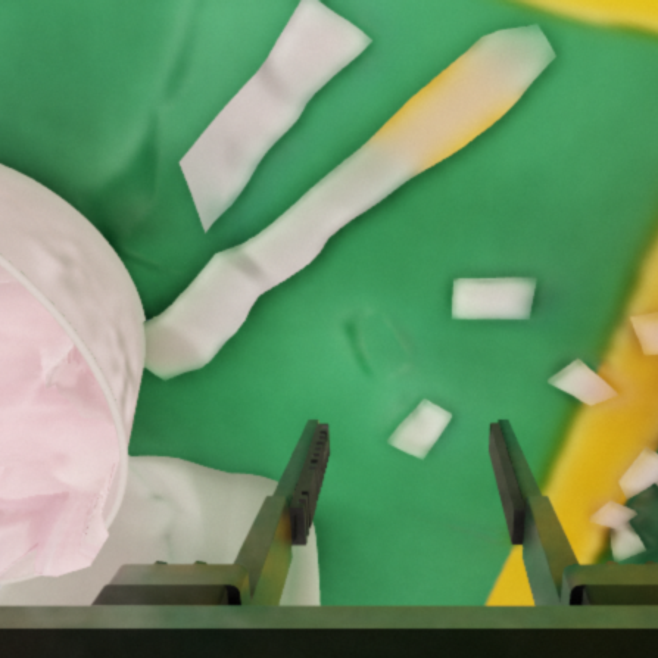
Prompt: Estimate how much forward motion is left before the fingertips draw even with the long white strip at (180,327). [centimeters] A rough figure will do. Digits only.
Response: 7

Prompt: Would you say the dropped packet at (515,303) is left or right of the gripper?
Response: right

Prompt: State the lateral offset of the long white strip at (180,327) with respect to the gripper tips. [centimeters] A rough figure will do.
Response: left 10

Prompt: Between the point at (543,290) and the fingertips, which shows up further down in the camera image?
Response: The fingertips

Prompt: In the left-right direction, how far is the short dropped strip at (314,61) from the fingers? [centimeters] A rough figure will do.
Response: left 4

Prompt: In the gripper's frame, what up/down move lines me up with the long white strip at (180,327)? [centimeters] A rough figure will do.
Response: up 2

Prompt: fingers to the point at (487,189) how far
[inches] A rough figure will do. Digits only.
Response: 5

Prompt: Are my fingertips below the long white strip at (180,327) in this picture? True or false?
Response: True

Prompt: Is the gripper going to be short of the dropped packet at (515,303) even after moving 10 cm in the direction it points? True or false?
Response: False

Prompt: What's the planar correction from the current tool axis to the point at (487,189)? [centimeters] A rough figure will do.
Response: right 3; up 8

